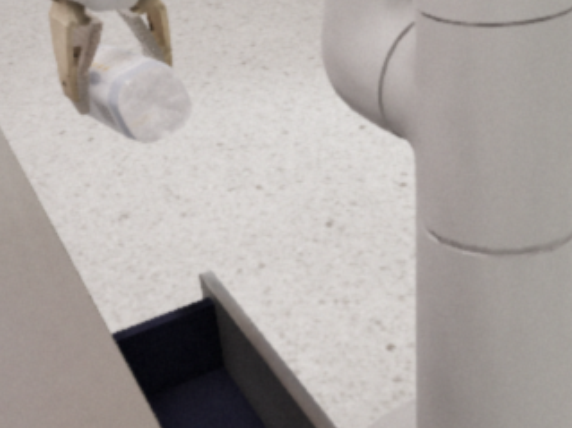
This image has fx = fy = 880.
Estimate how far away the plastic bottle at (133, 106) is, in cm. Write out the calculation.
Real size ≈ 6.6 cm
Edge pixels: (124, 136), (150, 58)
Size in pixels = √((150 - 124)² + (136 - 58)²) = 82 px
Distance = focal length · real size / size in pixels = 880 · 6.6 / 82 = 70.8 cm
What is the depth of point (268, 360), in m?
0.94
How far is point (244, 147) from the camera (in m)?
2.38
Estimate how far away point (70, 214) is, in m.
2.18
